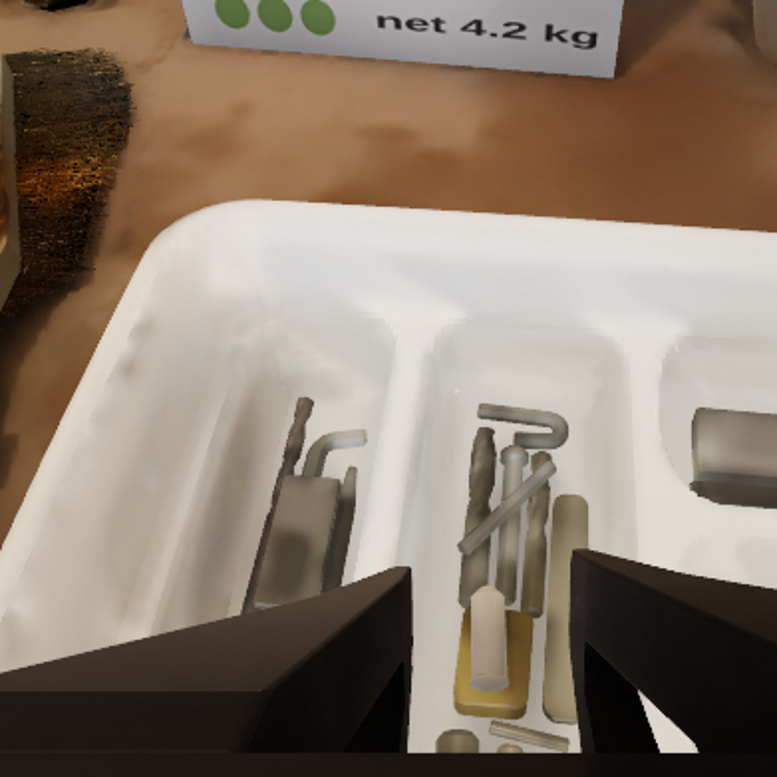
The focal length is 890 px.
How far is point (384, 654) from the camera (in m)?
0.09
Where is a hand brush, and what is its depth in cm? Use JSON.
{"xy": [18, 213], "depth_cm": 32.0}
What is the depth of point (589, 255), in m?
0.26
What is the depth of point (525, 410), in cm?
28.7
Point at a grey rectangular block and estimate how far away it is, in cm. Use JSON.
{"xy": [295, 531], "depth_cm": 24.9}
